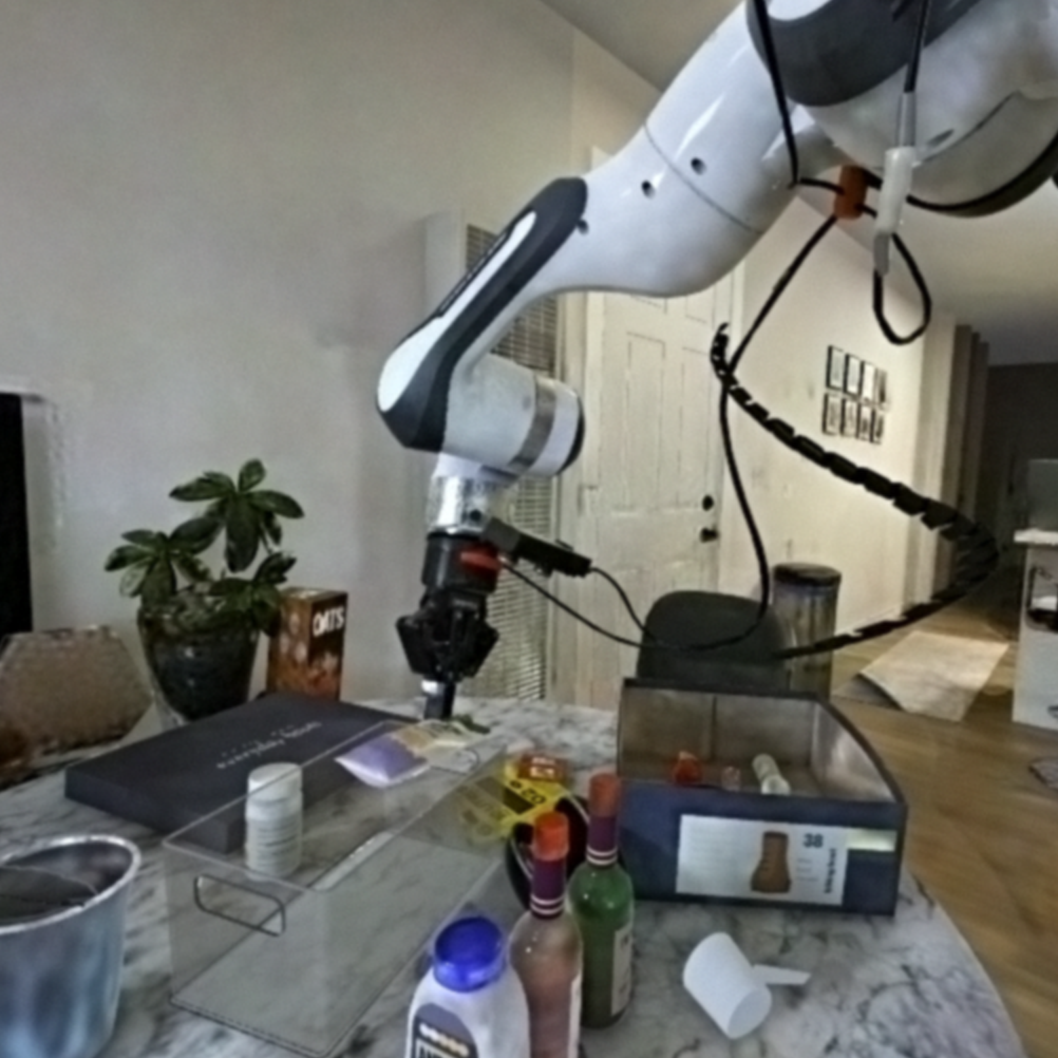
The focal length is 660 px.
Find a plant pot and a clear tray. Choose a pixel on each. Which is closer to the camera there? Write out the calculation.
Plant pot: at (187, 650), depth ≈ 104.3 cm
Clear tray: at (306, 865), depth ≈ 60.7 cm
Comparison: 60.7 < 104.3
Answer: clear tray
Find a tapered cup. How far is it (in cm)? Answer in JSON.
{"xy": [29, 969], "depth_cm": 39.9}
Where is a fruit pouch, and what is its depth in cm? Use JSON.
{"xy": [422, 741], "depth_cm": 53.4}
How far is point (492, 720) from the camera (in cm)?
103.1
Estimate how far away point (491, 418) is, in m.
0.543
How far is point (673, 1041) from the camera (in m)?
0.473
